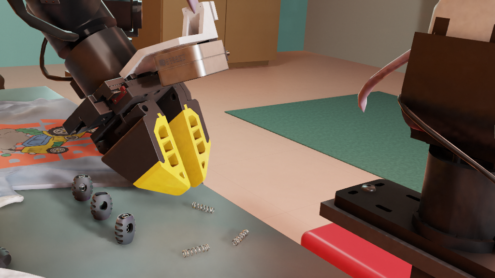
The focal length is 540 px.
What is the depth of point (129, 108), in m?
0.421
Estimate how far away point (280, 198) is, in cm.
159.7
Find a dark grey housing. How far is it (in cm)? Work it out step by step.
Pixel: (120, 226)
Endpoints: (123, 244), (126, 212)
Span in the image = √((126 − 123)² + (244 − 212)²) = 32 px
Physical span ≈ 2.2 cm
Distance = focal length × physical span ÷ span in the image = 540 × 2.2 ÷ 32 = 37.1 cm
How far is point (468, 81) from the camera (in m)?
0.328
